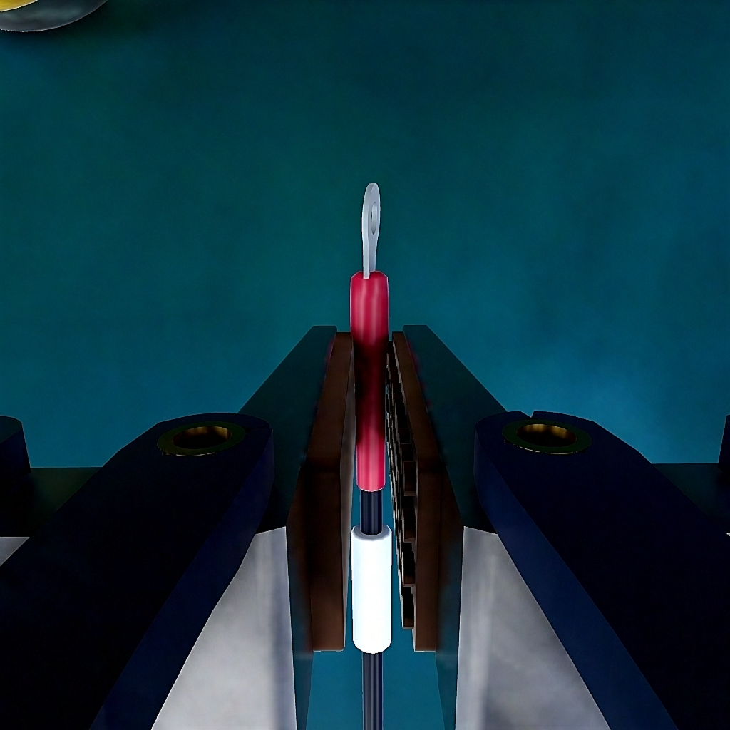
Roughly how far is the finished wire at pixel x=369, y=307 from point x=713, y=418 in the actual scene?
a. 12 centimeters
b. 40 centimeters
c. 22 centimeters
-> a
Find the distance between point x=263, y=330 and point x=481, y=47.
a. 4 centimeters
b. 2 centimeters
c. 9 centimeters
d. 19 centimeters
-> c
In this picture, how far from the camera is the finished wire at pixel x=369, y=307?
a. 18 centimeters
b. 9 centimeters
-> b
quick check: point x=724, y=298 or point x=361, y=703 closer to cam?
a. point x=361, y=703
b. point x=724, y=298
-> b
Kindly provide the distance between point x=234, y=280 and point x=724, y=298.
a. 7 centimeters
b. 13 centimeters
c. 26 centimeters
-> b
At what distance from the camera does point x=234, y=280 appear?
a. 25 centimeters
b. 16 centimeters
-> b
